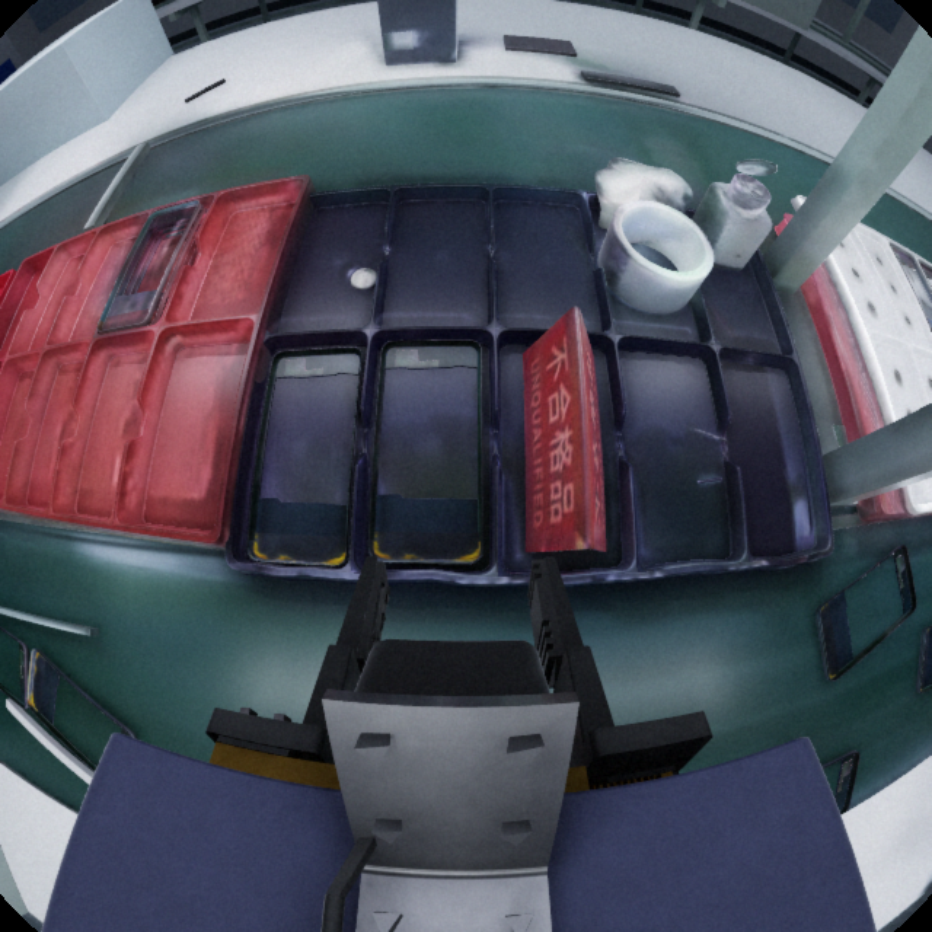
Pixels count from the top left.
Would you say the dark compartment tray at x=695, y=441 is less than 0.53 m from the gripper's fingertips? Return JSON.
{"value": true}
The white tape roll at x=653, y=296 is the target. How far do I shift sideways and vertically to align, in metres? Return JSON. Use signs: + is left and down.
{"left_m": -0.156, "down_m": -0.059}
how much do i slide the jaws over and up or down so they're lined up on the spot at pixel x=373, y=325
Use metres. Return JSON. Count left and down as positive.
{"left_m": 0.069, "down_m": -0.031}
